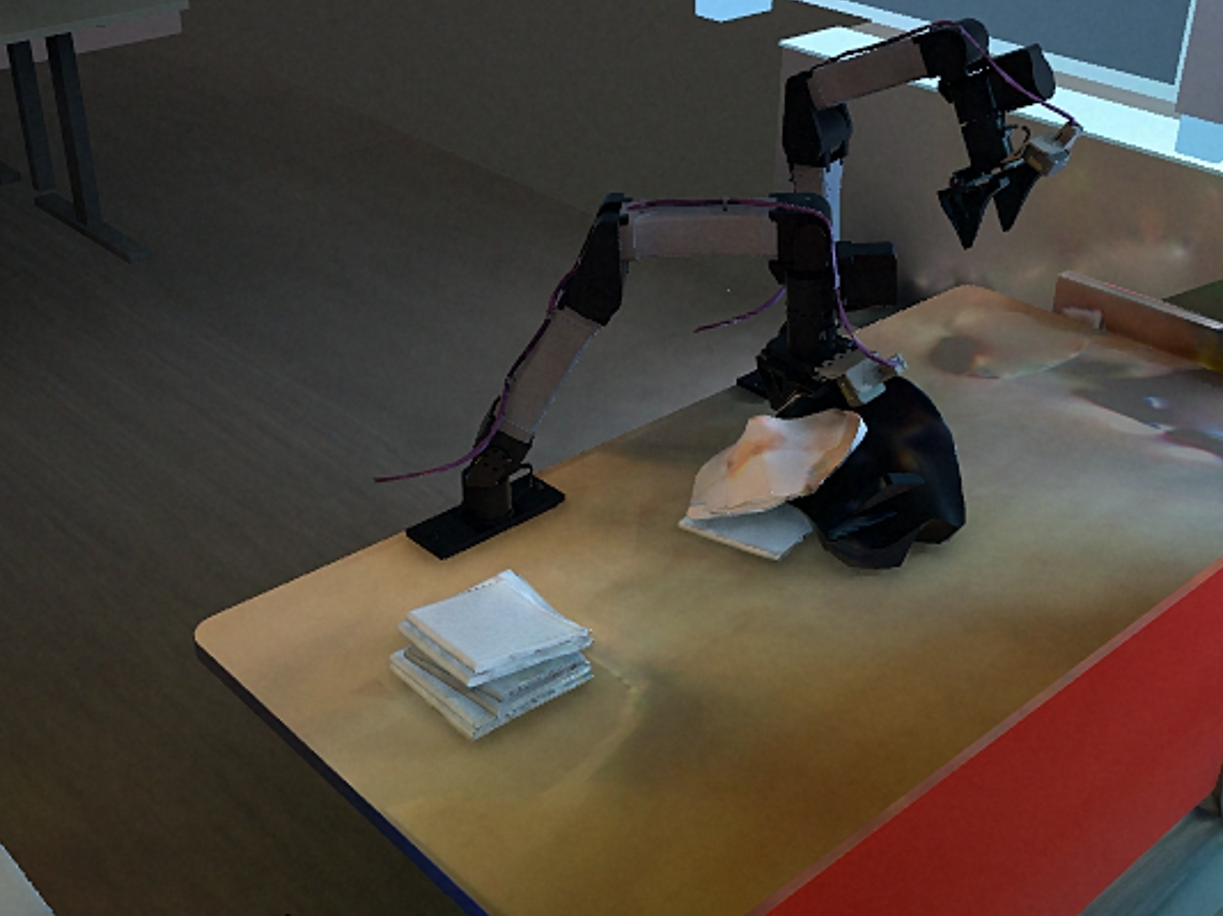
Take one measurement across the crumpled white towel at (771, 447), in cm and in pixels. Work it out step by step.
True span ≈ 11.4 cm
Endpoints: (766, 416), (782, 503)
Apparent span = √((782 − 766)² + (503 − 416)²) = 88 px
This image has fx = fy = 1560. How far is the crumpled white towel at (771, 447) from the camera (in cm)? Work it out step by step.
Distance = focal length × true span ÷ apparent span = 1560 × 11.4 ÷ 88 = 202.1 cm
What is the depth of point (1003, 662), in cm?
178.3
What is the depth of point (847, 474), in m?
1.938
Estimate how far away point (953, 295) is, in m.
2.653
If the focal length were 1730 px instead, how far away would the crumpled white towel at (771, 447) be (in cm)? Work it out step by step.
Distance = focal length × true span ÷ apparent span = 1730 × 11.4 ÷ 88 = 224.1 cm
